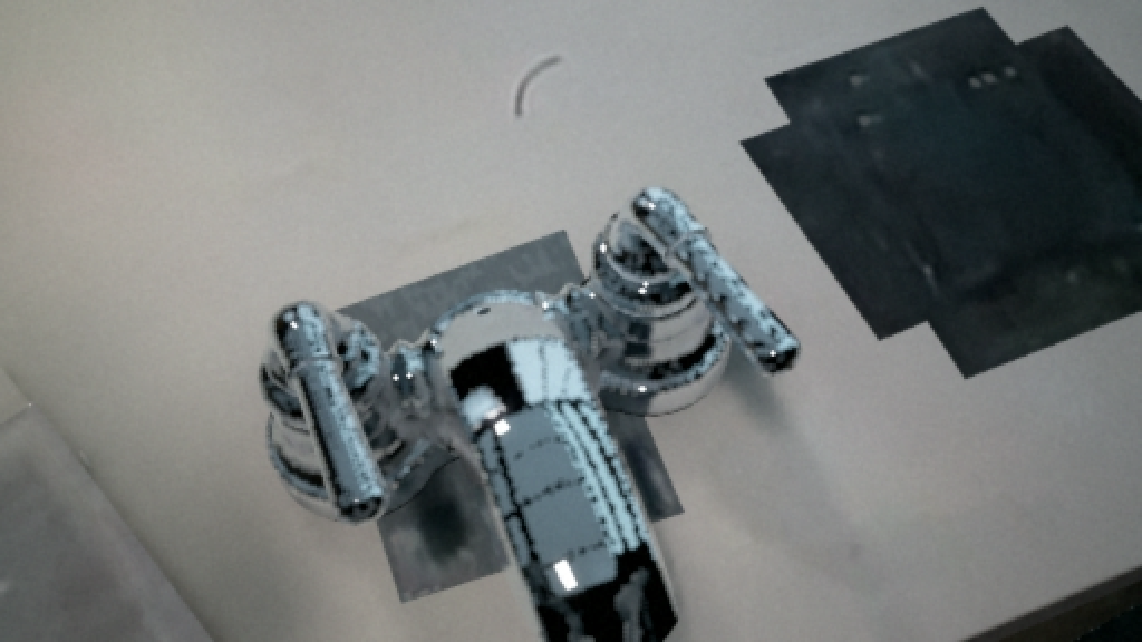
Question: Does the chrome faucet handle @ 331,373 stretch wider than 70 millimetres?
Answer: nope

